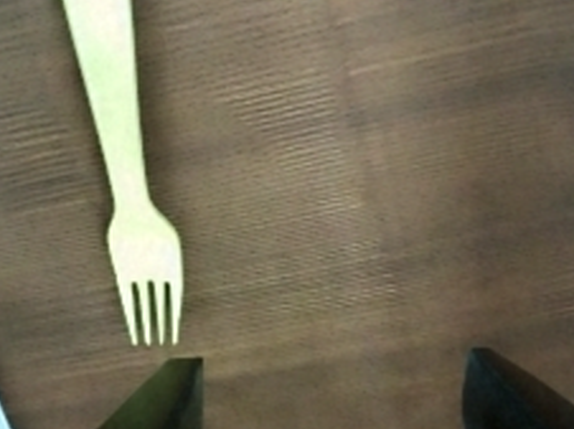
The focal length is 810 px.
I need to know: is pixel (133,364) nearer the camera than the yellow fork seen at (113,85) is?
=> No
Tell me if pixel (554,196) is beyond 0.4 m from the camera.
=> No
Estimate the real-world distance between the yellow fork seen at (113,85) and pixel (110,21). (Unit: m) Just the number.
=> 0.019
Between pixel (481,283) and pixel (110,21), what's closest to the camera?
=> pixel (110,21)
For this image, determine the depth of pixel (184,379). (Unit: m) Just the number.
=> 0.111
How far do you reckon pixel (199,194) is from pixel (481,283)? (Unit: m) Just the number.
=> 0.106
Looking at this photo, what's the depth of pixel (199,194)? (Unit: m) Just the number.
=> 0.281
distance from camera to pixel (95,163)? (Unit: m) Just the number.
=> 0.278
